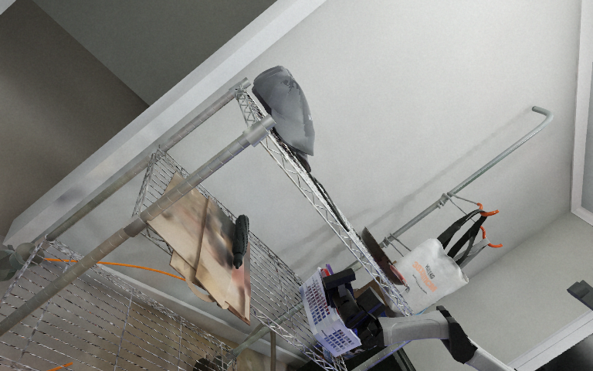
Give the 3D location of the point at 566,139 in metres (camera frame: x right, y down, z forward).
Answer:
(1.638, -0.279, 2.014)

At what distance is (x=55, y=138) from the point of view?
1788 millimetres

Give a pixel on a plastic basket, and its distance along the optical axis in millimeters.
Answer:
(333, 326), 1060 millimeters

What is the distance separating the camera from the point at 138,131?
43.27 inches

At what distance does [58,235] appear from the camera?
3.340 ft

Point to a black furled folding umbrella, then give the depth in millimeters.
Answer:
[238,240], 907 millimeters

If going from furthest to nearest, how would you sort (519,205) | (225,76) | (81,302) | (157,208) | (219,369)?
1. (519,205)
2. (219,369)
3. (81,302)
4. (225,76)
5. (157,208)

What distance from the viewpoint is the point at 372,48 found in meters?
1.232

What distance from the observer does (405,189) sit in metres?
1.764

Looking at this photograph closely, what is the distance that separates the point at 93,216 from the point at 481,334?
2.501 metres

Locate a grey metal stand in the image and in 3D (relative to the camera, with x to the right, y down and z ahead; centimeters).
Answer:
(459, 187), at (81.5, 1.0, 166.4)

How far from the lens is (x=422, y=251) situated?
4.465 ft

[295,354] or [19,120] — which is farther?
[295,354]

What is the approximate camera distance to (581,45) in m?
1.584

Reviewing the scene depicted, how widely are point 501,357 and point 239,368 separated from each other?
5.621 feet

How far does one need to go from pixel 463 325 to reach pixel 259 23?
2.434 metres

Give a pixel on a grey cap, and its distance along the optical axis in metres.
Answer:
(288, 113), 0.733 metres

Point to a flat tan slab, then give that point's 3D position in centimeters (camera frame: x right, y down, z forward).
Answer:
(218, 241), at (-20.4, 14.6, 86.5)

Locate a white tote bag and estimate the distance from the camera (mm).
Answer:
(426,276), 1403 mm

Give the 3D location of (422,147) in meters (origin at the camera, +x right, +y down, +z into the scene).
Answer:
(0.618, -0.187, 1.624)

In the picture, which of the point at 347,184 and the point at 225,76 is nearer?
the point at 225,76

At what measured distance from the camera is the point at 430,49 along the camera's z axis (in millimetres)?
1319

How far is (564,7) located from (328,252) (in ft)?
5.097
